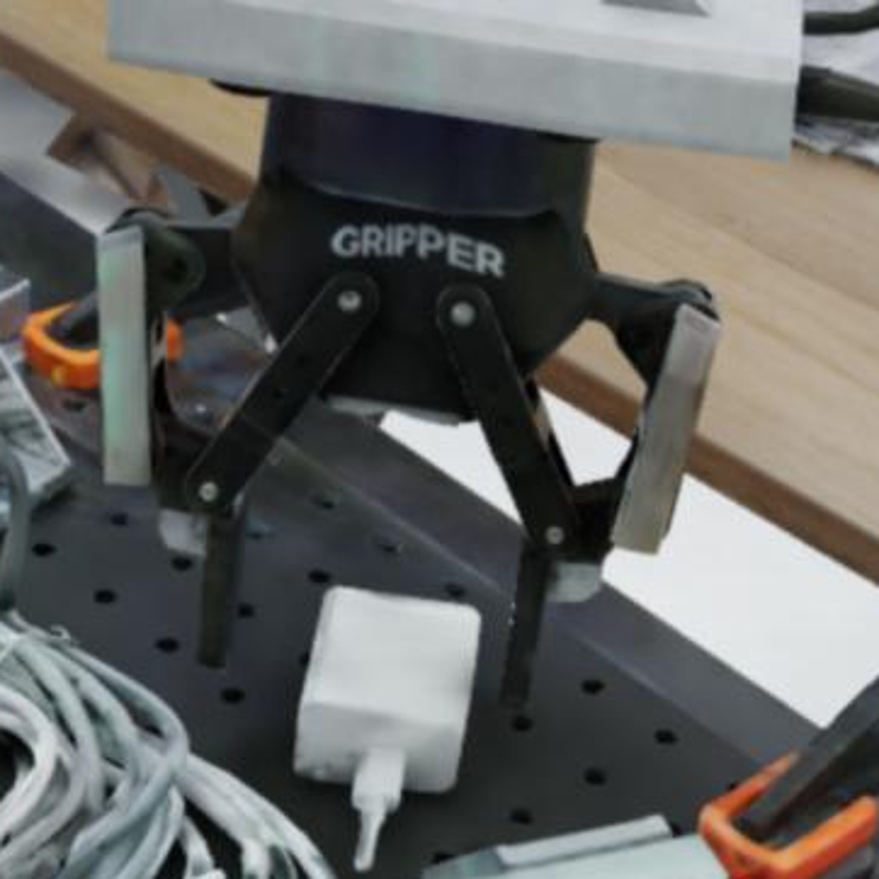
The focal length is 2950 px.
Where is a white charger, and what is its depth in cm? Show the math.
Pixel: (353, 717)
Endpoints: (299, 719), (460, 745)
Span in pixels = √((460 - 299)² + (745 - 719)²) = 163 px
Physical span ≈ 3.8 cm
Distance = focal length · physical span / span in pixels = 2950 · 3.8 / 163 = 68.8 cm
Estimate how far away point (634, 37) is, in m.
0.558
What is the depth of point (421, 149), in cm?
62.9
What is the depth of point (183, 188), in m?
1.173
